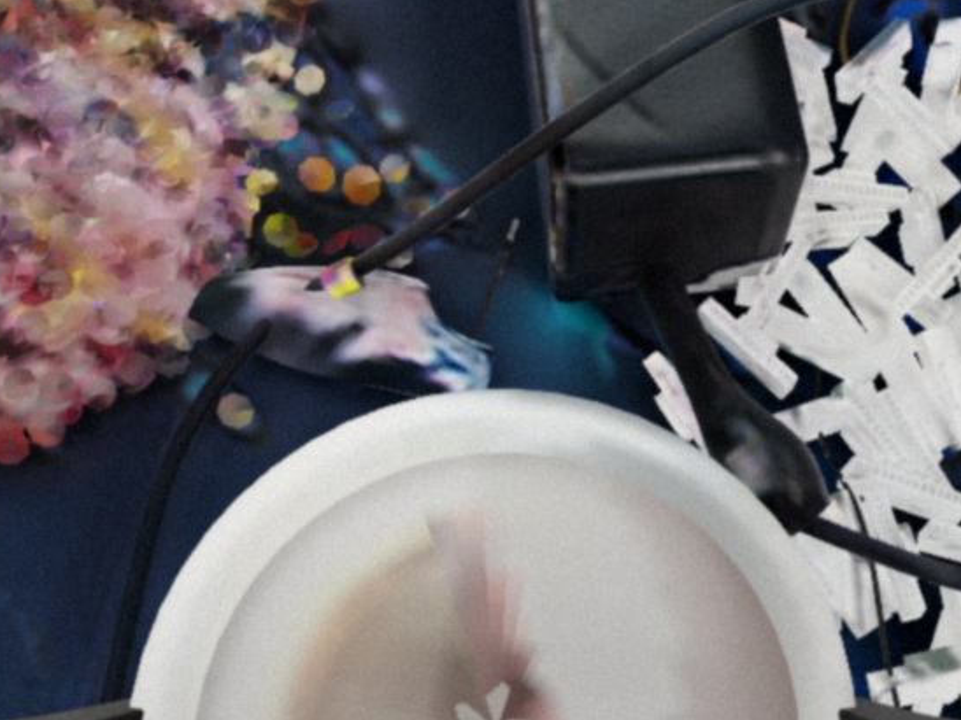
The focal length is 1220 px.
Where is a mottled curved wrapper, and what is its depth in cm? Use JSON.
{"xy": [395, 310], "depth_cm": 28.7}
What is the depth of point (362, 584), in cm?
13.4
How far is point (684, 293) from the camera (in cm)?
28.0
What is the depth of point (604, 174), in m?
0.260
